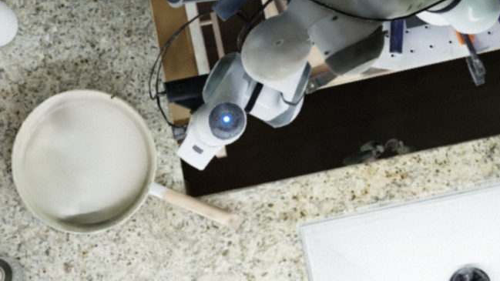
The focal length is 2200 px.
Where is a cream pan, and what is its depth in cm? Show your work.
Location: (98, 182)
Endpoints: (123, 100), (127, 219)
Apparent size = sqrt((127 - 123)^2 + (219 - 100)^2) = 119 px
True size: about 23.6 cm
Depth = focal length * true size / apparent size = 2200 * 23.6 / 119 = 436.3 cm
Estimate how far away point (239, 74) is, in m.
4.142
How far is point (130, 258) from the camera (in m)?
4.377
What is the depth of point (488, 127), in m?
5.265
